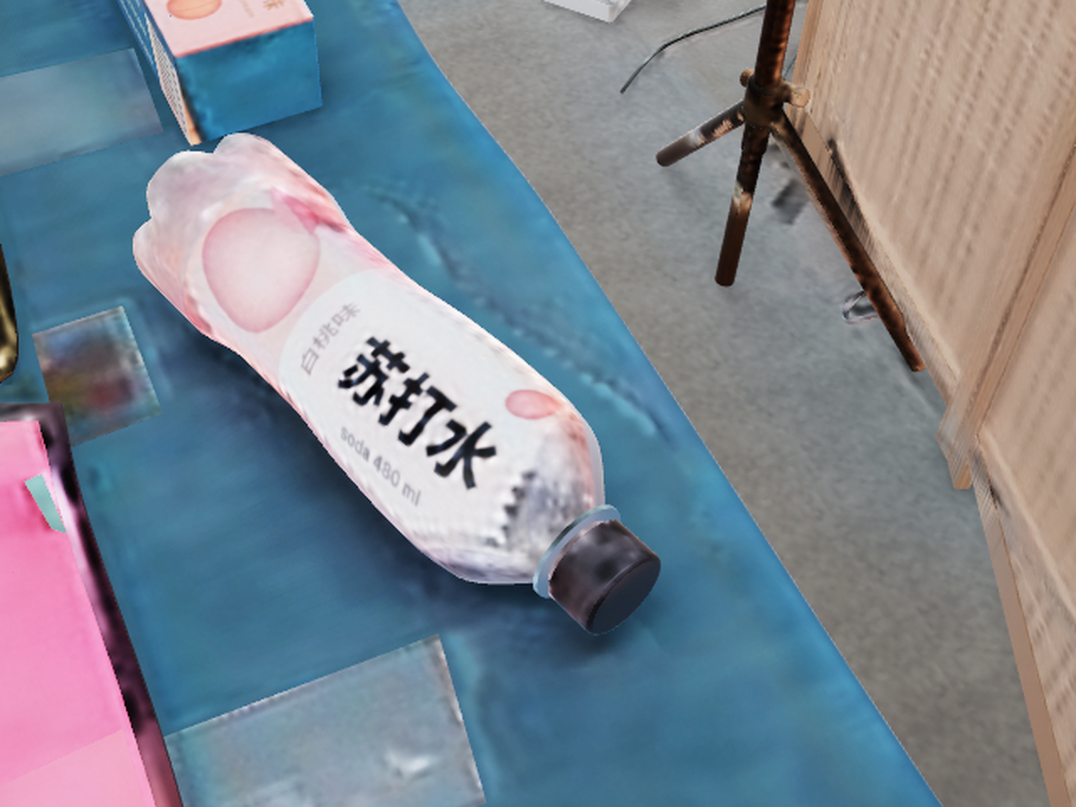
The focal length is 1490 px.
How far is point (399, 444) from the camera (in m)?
0.42
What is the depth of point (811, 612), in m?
0.46
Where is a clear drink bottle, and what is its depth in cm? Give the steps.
Location: (266, 239)
Edge pixels: (309, 428), (438, 297)
Span in the image = √((438 - 309)² + (428 - 297)²) = 184 px
Actual span ≈ 5.6 cm
Distance = focal length · actual span / span in the image = 1490 · 5.6 / 184 = 45.3 cm
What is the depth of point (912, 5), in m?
1.35
